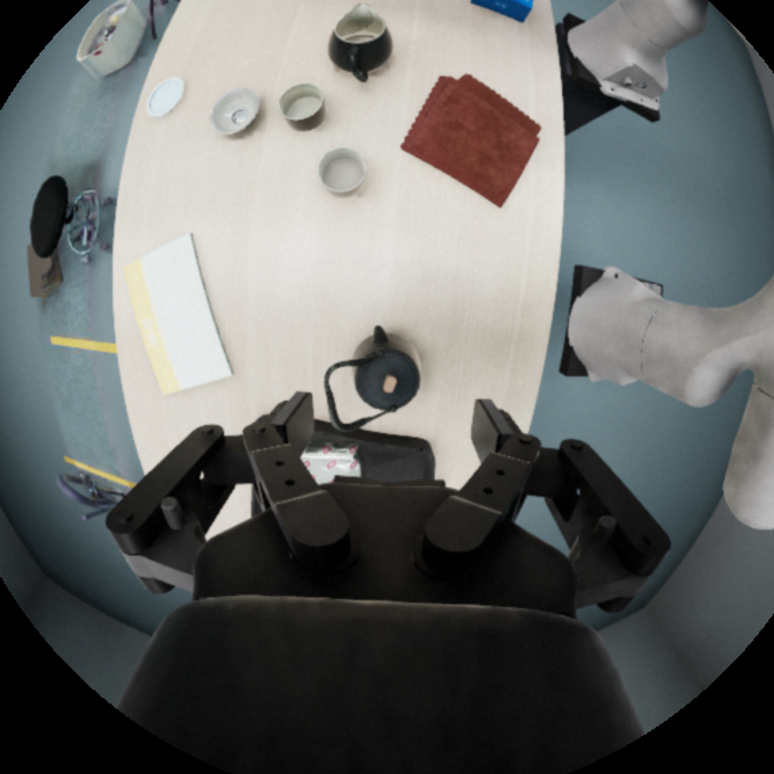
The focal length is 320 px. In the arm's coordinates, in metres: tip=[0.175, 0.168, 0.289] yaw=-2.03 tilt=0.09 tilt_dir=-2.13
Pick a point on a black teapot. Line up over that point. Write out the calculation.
Black teapot: at (387, 382)
Spot straight below the gripper: (379, 325)
Error right in the image ~ 0.010 m
Error up in the image ~ -0.060 m
Image right, in the arm's axes = (cos(yaw), sin(yaw)) = (cos(-2.03), sin(-2.03)) = (-0.443, -0.896)
Image up, in the arm's axes = (-sin(yaw), cos(yaw)) = (0.896, -0.443)
Move = error right * image right + error up * image up = 0.010 * (-0.443, -0.896) + (-0.060) * (0.896, -0.443) = (-0.058, 0.018) m
Target = tip + move = (0.175, 0.168) + (-0.058, 0.018) = (0.117, 0.186) m
Distance to move = sqrt((-0.058)**2 + 0.018**2) = 0.061 m
Lined up before the move (within 0.02 m)? 0.061 >= 0.02, so no
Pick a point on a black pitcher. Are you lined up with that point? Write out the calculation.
Black pitcher: at (359, 49)
Spot straight below the gripper: (379, 325)
Error right in the image ~ -0.044 m
Error up in the image ~ 0.353 m
Image right, in the arm's axes = (cos(yaw), sin(yaw)) = (cos(-2.03), sin(-2.03)) = (-0.443, -0.896)
Image up, in the arm's axes = (-sin(yaw), cos(yaw)) = (0.896, -0.443)
Move = error right * image right + error up * image up = -0.044 * (-0.443, -0.896) + 0.353 * (0.896, -0.443) = (0.336, -0.117) m
Target = tip + move = (0.175, 0.168) + (0.336, -0.117) = (0.511, 0.051) m
Distance to move = sqrt(0.336**2 + (-0.117)**2) = 0.356 m
Lined up (within 0.02 m)? 0.356 >= 0.02, so no
